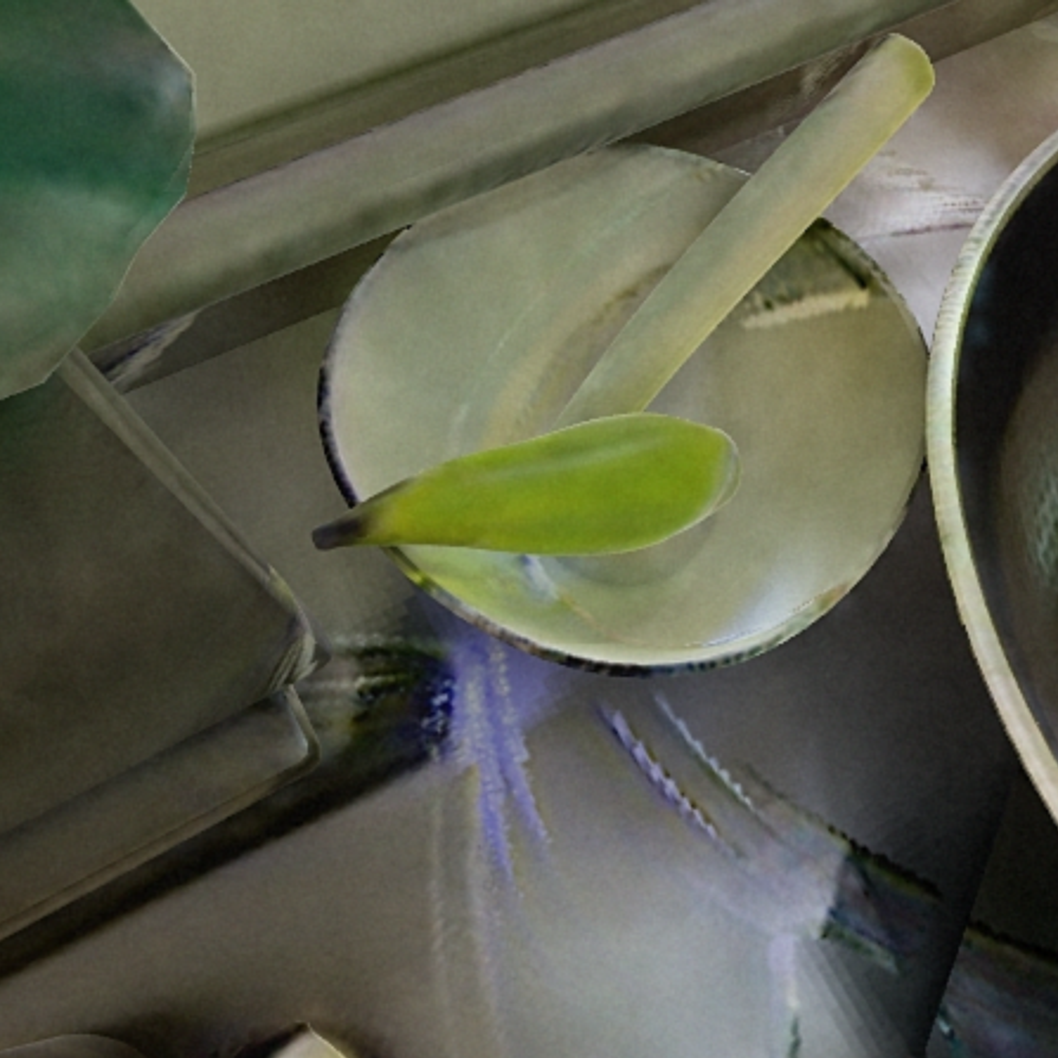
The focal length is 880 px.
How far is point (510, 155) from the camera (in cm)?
20.9
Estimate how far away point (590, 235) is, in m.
0.262
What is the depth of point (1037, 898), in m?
0.244
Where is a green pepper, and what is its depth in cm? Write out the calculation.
Pixel: (476, 502)
Edges: (515, 442), (537, 556)
Span in pixels = sqrt((537 - 515)**2 + (556 - 442)**2) = 116 px
Real span ~ 2.6 cm
Depth = focal length * real span / span in pixels = 880 * 2.6 / 116 = 19.7 cm
